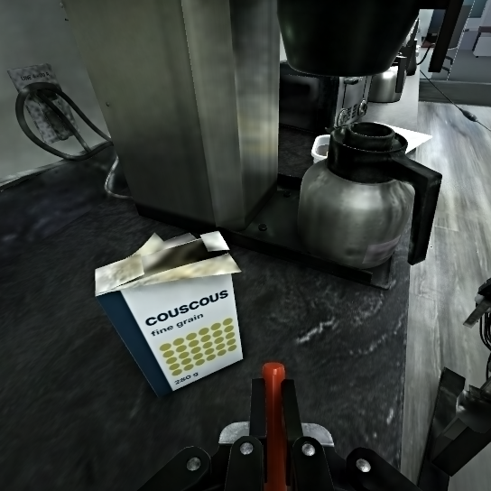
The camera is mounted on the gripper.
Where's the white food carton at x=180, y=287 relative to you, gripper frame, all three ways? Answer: Left by 69 millimetres, up by 35 millimetres, forward by 70 millimetres
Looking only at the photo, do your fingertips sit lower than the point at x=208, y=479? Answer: No
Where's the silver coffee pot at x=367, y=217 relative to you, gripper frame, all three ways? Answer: Right by 126 millimetres, up by 77 millimetres, forward by 212 millimetres
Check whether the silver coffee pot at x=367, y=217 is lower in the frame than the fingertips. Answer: No
